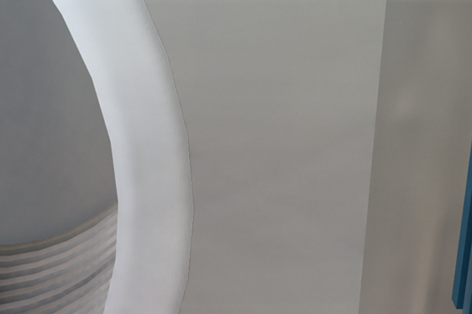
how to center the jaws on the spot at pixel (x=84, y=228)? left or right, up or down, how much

Move 0.025 meters left and 0.043 meters down to align with the spot at pixel (x=84, y=228).

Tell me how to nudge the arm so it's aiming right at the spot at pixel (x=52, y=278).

Move the gripper 0.030 meters left and 0.046 meters down.

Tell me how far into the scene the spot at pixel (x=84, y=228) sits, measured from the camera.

0.179 meters, roughly.

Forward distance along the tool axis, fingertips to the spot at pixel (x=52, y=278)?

Something like 0.070 meters.

